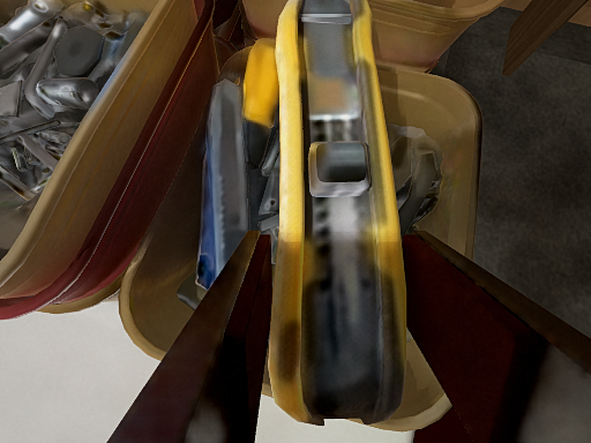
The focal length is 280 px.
I'm trying to tell which is farther from the camera, the grey metal hardware seen at (30,92) or the yellow utility knife seen at (358,327). Answer in a sentence.
Answer: Between the grey metal hardware seen at (30,92) and the yellow utility knife seen at (358,327), the object deeper in the scene is the grey metal hardware.
What depth does the camera see pixel (137,286) at? Answer in a sentence.
Answer: Pixel (137,286) appears at a camera distance of 14.0cm.
Pixel (383,94) is how far from the camera? Answer in a sentence.
Answer: The distance between the lens and pixel (383,94) is 19.1cm.
am i right that pixel (238,323) is further from camera than pixel (34,145)
Answer: Nope
Give me the direct distance from pixel (238,323) to the grey metal hardware seen at (30,92). Answer in a sentence.
Answer: Taking depth into account, pixel (238,323) and the grey metal hardware seen at (30,92) are 20.8cm apart.
